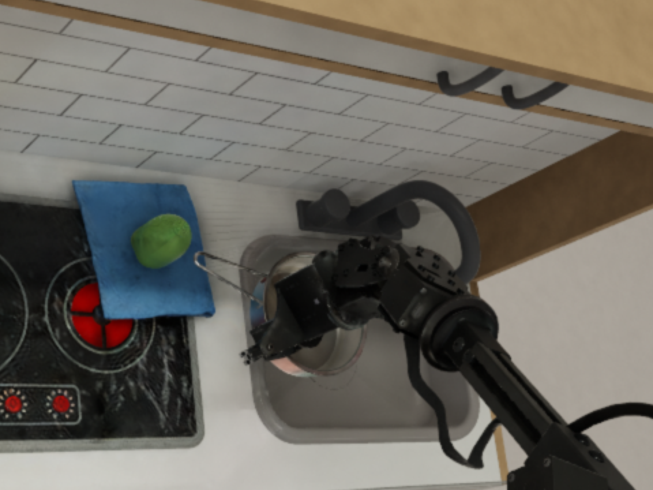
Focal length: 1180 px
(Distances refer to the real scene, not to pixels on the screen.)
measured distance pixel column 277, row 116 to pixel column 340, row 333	17.8 cm
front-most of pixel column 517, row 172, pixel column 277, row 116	Pixel column 277, row 116
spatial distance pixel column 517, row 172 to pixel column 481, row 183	3.5 cm
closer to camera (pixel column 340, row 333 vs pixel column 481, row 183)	Pixel column 340, row 333
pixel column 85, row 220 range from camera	90.7 cm
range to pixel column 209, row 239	98.1 cm
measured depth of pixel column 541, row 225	107.6 cm
